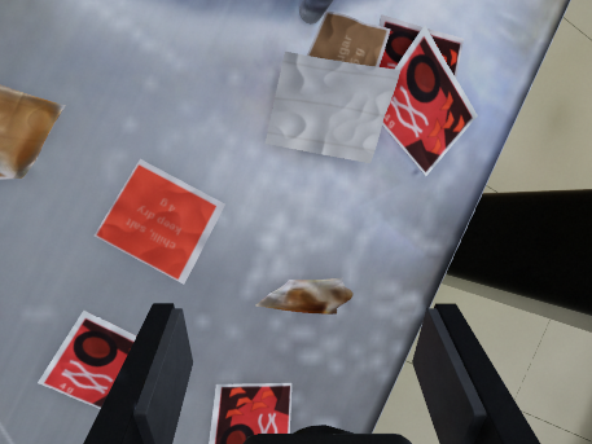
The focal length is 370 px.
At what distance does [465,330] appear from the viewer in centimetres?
11.0

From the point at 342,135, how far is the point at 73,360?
0.646ft

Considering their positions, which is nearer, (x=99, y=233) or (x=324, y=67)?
(x=99, y=233)

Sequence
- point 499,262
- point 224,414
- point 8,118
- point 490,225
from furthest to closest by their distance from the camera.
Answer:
point 490,225
point 499,262
point 224,414
point 8,118

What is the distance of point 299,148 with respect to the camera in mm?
223

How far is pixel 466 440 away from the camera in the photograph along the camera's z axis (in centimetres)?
9.4

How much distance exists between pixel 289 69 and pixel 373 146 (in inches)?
2.64

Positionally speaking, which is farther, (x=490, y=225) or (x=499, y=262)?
(x=490, y=225)

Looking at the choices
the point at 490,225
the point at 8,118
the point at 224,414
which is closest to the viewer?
the point at 8,118

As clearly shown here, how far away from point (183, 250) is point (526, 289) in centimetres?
48.8

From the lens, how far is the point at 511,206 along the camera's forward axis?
0.60 meters

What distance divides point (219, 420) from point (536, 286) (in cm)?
45.7

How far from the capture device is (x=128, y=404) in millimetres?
88

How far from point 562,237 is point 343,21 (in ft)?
1.45

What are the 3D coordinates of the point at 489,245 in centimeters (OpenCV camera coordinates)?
(30.8, 3.7, 60.5)

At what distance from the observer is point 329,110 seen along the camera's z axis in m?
0.22

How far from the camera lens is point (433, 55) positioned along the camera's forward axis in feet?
0.78

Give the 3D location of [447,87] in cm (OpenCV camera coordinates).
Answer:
(9.6, -8.6, 24.2)

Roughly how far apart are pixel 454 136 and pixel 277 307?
0.16m

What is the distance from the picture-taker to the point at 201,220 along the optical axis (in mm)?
213

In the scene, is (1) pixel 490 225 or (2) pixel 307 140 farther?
(1) pixel 490 225

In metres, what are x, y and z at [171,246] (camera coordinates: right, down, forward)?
(-0.070, 0.014, 0.209)

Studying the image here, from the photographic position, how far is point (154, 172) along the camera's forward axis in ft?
0.68
